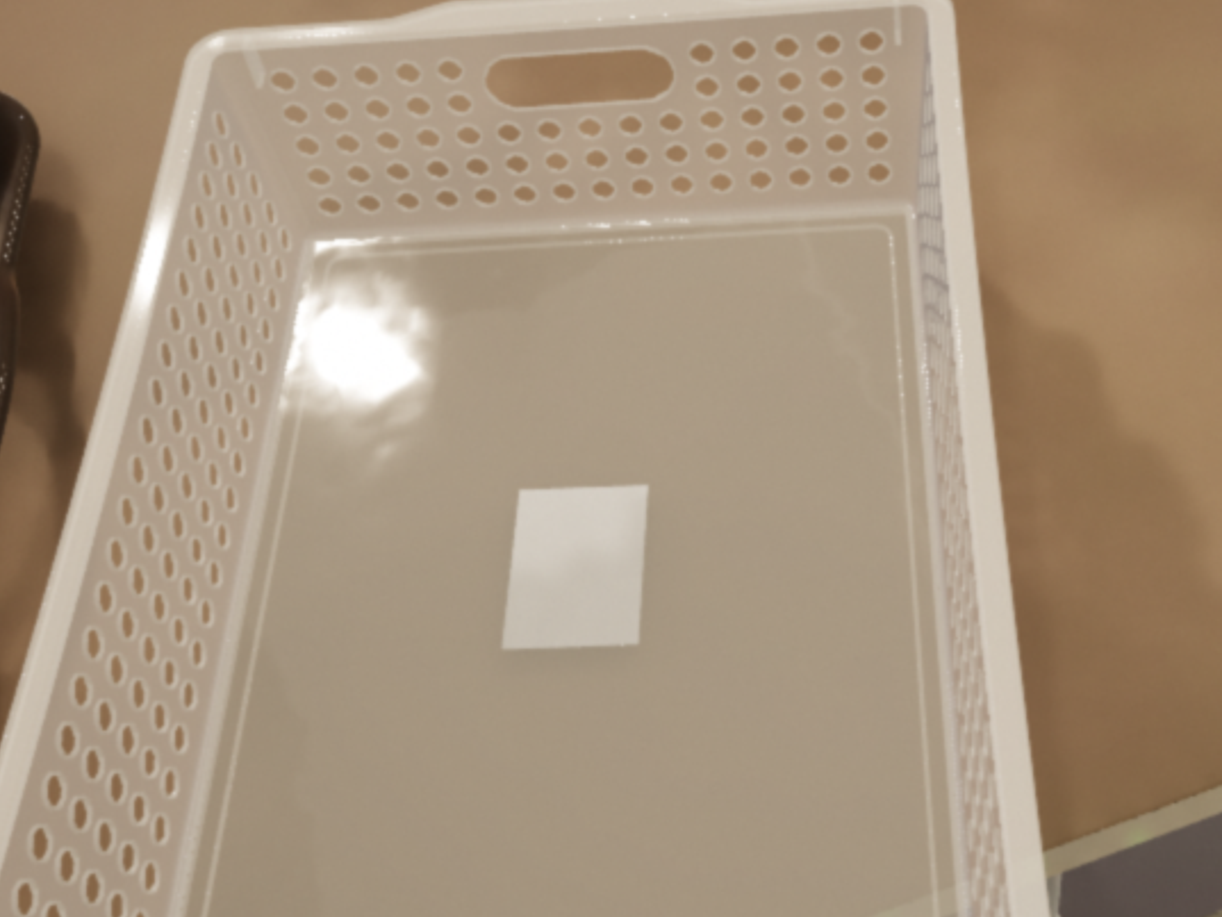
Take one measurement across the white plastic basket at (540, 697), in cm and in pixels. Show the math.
Actual size ≈ 21.2 cm
Edge pixels: (55, 560), (1003, 516)
Size in pixels = √((1003 - 55)² + (560 - 516)²) = 949 px
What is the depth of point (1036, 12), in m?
0.604
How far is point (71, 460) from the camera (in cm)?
51.0
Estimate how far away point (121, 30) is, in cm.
62.4
